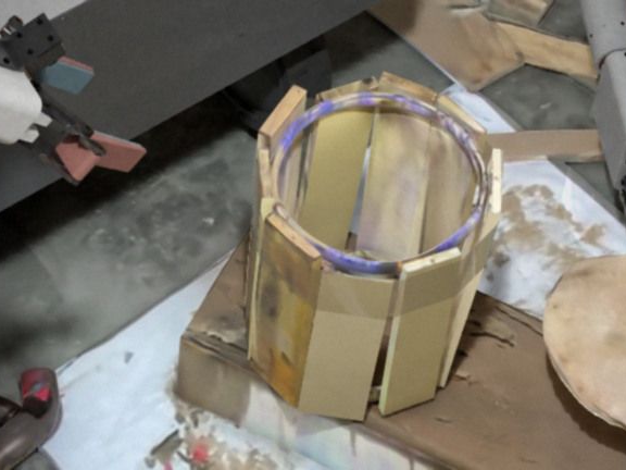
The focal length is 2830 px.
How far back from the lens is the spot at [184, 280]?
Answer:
2.40 meters.
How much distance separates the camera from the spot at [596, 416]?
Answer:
2.24 meters.
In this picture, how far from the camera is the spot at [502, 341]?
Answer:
2.27 meters.
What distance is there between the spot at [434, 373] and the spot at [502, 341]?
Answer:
0.10 meters.
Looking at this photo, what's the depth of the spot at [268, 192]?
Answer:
2.08 meters.
